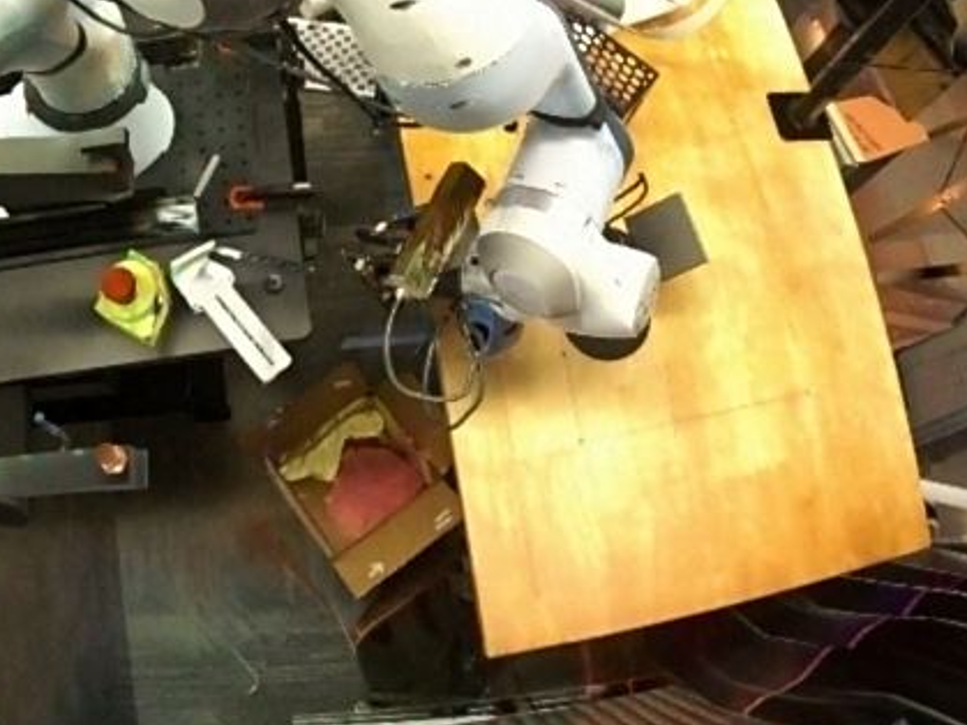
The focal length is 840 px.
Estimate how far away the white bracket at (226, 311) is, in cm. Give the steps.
Actual span ~ 17.4 cm
Opposite edges: (189, 254), (271, 380)
Apparent span = sqrt((271 - 189)**2 + (380 - 254)**2) = 150 px
Depth = focal length * actual span / apparent span = 840 * 17.4 / 150 = 97.4 cm
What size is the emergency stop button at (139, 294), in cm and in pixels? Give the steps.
Actual span ~ 8.6 cm
Opposite edges: (122, 329), (156, 261)
Apparent span = sqrt((156 - 122)**2 + (329 - 261)**2) = 76 px
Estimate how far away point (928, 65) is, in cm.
123.8
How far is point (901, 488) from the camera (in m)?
0.94
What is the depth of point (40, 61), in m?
0.66
